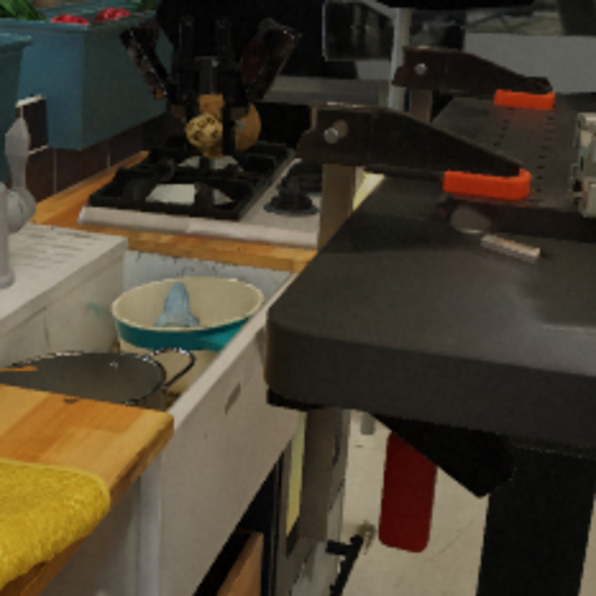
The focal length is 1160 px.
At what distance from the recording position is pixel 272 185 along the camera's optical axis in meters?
1.146

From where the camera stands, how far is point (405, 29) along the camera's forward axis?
177.8 cm

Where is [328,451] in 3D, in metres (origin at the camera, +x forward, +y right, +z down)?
(0.589, 0.015, 0.078)

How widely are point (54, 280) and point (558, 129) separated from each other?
39.9 centimetres

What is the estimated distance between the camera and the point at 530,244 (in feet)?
1.624

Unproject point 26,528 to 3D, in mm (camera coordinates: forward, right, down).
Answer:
(473, -112, 95)

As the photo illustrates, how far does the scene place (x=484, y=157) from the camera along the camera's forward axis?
51.9 centimetres

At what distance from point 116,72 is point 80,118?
0.083 metres

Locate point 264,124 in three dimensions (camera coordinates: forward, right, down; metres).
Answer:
(2.668, -0.077, -0.401)

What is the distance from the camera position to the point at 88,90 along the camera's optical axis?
106.8 centimetres

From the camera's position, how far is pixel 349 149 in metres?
0.531

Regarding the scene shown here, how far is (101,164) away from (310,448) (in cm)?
70.6

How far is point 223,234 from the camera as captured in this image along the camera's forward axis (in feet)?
3.301

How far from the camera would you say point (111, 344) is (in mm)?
1007

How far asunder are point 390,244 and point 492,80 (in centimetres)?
32.4

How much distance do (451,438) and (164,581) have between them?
23.7 cm

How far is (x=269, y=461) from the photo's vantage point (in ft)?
3.071
